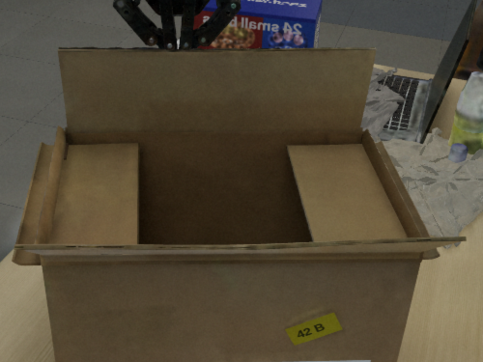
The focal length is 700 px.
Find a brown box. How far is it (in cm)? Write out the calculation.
Location: (239, 268)
Edges: (17, 237), (466, 237)
Span in pixels = 466 − 17 = 449 px
True span ≈ 38.1 cm
Depth = focal length × true span / span in pixels = 700 × 38.1 / 449 = 59.4 cm
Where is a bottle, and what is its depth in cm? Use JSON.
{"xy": [471, 120], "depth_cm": 117.0}
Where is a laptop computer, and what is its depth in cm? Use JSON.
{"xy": [418, 96], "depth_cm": 139.3}
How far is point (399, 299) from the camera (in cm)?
63.5
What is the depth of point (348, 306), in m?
0.636
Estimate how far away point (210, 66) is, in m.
0.721
